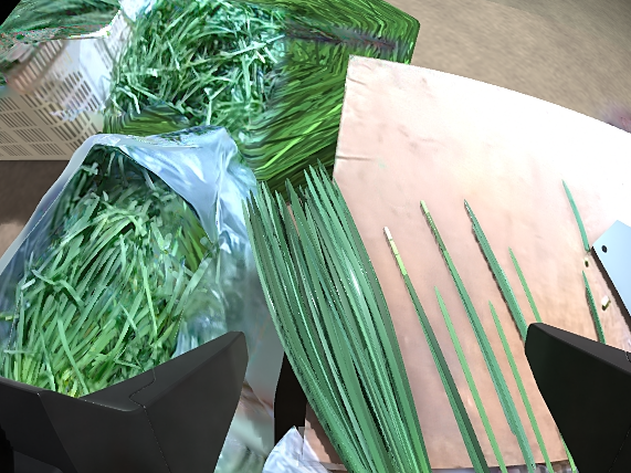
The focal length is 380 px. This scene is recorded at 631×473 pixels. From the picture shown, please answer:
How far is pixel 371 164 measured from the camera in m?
0.364

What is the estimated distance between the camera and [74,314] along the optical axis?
46.5 centimetres

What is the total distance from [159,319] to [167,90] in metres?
0.569

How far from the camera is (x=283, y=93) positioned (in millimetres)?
744

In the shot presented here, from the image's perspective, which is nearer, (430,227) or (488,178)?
(430,227)

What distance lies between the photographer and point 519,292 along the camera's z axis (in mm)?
314

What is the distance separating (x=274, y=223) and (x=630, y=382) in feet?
0.917

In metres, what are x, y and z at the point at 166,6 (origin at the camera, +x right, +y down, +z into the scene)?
(-0.379, -0.565, 0.766)

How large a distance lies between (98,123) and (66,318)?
21.43 inches

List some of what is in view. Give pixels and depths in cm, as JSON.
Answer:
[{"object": "green leaf", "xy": [473, 389], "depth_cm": 28.0}, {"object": "steel cleaver", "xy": [629, 277], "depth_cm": 31.1}, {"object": "wooden cutting board", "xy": [606, 176], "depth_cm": 37.1}, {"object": "green onion stalk", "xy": [481, 337], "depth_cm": 29.5}]

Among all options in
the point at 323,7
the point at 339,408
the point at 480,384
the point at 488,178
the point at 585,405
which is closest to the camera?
the point at 585,405

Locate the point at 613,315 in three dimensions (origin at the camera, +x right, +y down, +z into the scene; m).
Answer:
(0.312, 0.082, 0.303)

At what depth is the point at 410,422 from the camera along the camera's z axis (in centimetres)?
25.0

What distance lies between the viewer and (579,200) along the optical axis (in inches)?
13.98

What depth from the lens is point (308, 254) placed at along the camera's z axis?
0.296 meters

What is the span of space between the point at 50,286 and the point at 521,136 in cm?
66.6

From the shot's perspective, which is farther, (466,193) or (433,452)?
(466,193)

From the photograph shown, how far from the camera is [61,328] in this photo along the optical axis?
0.387 metres
